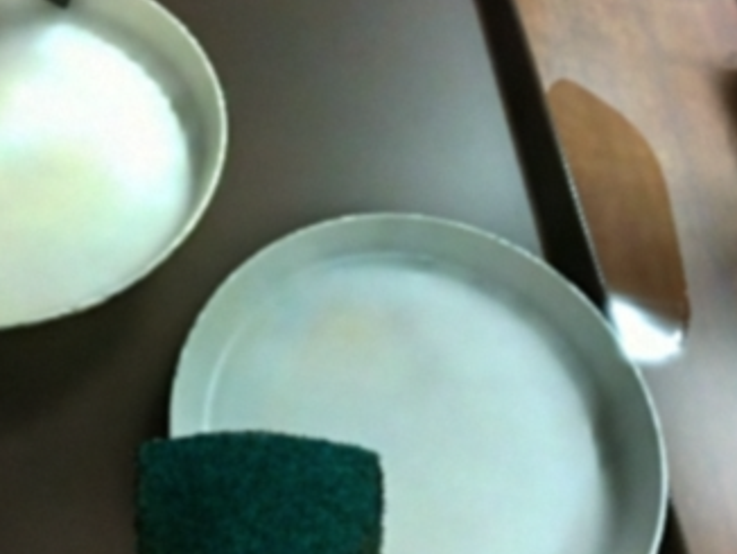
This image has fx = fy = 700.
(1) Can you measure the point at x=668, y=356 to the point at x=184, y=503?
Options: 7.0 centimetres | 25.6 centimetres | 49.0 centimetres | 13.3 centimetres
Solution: 25.6 centimetres
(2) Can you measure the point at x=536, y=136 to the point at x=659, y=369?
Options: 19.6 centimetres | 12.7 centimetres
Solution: 12.7 centimetres
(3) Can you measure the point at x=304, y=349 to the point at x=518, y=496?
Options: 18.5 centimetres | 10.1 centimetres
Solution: 10.1 centimetres
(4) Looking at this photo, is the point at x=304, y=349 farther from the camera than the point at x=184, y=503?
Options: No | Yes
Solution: Yes
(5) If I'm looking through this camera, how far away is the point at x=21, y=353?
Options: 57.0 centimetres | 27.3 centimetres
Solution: 27.3 centimetres
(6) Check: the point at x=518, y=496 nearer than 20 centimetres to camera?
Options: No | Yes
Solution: No
